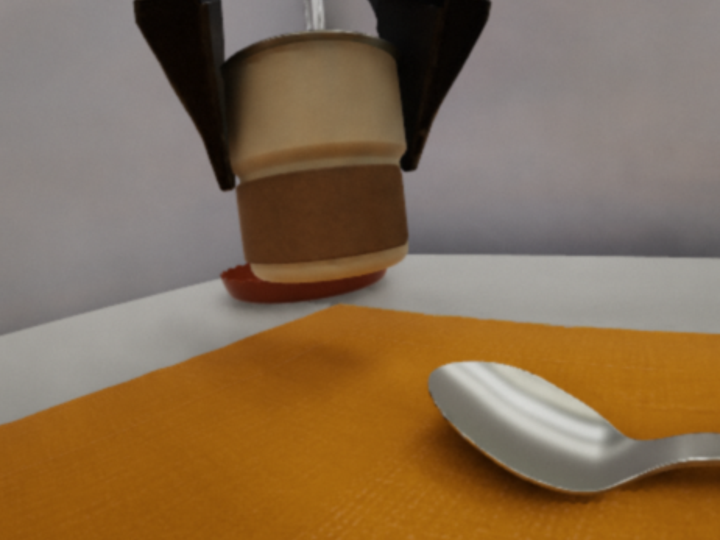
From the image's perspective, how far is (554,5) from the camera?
0.354 m

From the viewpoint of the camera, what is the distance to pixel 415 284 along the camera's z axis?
33.0 cm

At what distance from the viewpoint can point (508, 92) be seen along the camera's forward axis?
1.413 ft

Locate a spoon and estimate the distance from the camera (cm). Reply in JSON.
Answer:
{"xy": [480, 400], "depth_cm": 9.9}

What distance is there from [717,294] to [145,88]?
2.099ft

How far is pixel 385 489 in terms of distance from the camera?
0.085 m

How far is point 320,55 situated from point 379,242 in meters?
0.066

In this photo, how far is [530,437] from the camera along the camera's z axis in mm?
89

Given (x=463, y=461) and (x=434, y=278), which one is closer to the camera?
(x=463, y=461)

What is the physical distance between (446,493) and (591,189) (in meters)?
0.439

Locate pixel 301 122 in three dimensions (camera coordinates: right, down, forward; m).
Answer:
(-0.019, -0.046, 0.110)

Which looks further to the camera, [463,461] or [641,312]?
[641,312]

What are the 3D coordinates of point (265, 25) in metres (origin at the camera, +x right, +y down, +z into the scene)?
(-0.168, -0.423, 0.534)

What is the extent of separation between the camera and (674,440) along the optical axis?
0.207 ft

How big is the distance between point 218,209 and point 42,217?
0.822ft

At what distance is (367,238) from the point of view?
0.398 ft

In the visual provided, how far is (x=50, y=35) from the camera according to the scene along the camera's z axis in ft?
0.917

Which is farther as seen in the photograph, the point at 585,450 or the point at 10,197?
the point at 10,197
